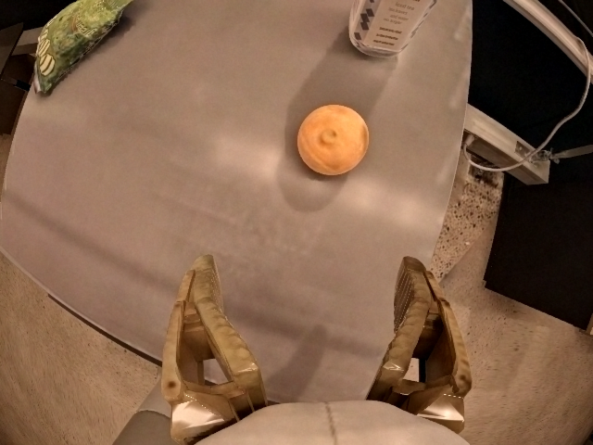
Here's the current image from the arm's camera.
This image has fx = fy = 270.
For this image, determine the depth of pixel [349, 128]. (in inches) Number only.
Answer: 7.1
Any idea how far pixel [349, 128] is from pixel [256, 399], in inches? Number only.
Answer: 6.7
Estimate the camera's range to the green chip bag seen at [69, 49]. (in inches) Number only.
Answer: 7.9
farther from camera: pixel [256, 399] than pixel [67, 38]?
Answer: No.
How far off is the green chip bag seen at [69, 49] from the orange seen at [337, 129], in inches? Number only.
Answer: 14.0
Of the orange seen at [337, 129] and pixel [248, 369], which is a longer way from the camera?
Answer: orange seen at [337, 129]
How far is pixel [248, 369] away from pixel [180, 324], in inches? Number only.
Answer: 1.4
Report the depth value at pixel [180, 324]. (in inches) Number only.
Answer: 3.6
